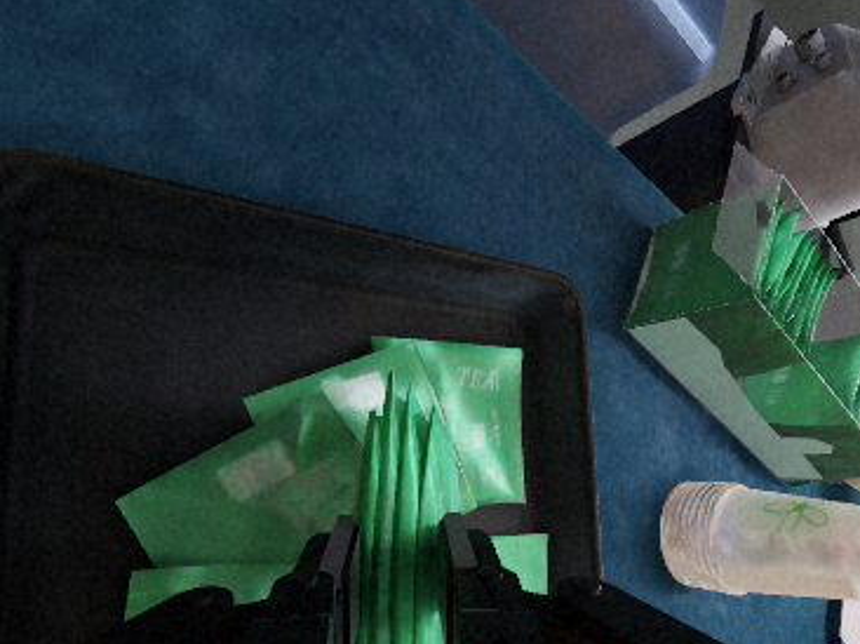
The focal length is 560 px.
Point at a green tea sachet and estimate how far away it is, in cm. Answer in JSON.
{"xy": [240, 490], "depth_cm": 22.0}
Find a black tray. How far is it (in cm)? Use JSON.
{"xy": [48, 264], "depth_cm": 20.0}
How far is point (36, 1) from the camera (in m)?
0.209
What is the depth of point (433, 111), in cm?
31.4
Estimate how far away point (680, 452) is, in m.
0.414
